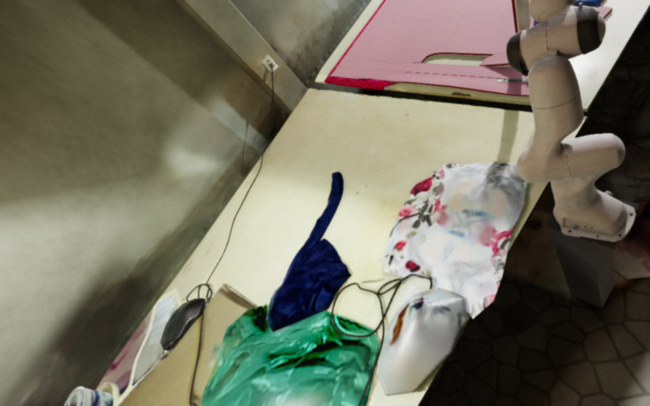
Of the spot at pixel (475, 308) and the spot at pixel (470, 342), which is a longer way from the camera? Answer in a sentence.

Looking at the spot at pixel (475, 308) and the spot at pixel (470, 342), the one further back is the spot at pixel (470, 342).

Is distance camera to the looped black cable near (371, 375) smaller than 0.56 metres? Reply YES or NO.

NO

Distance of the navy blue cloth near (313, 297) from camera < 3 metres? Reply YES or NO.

YES

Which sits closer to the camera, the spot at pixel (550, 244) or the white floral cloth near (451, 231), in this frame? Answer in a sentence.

Of the spot at pixel (550, 244) and the white floral cloth near (451, 231), the camera is closer to the white floral cloth near (451, 231).

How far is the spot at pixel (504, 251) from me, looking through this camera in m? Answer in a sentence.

From where the picture was taken, the spot at pixel (504, 251) is about 1.32 metres away.

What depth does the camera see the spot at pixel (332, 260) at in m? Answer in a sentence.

The spot at pixel (332, 260) lies at roughly 1.79 metres from the camera.

